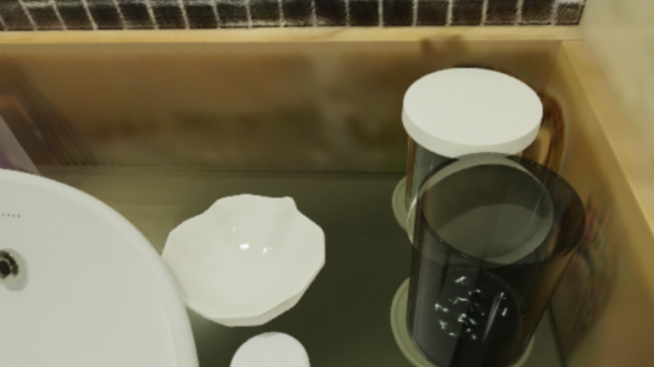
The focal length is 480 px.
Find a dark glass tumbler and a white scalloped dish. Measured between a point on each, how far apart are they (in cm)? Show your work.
Dark glass tumbler: at (495, 203), depth ≈ 25.5 cm
White scalloped dish: at (271, 240), depth ≈ 32.0 cm
Offset in the image plane ≈ 13.0 cm
Depth offset = 32.0 − 25.5 = 6.5 cm
Distance = √(offset in the image plane² + depth offset²) = √(13.0² + 6.5²) = 14.5 cm
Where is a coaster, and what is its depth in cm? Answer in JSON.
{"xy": [412, 352], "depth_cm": 27.3}
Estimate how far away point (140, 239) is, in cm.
28.1
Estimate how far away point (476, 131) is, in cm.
26.8
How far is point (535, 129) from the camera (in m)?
0.270
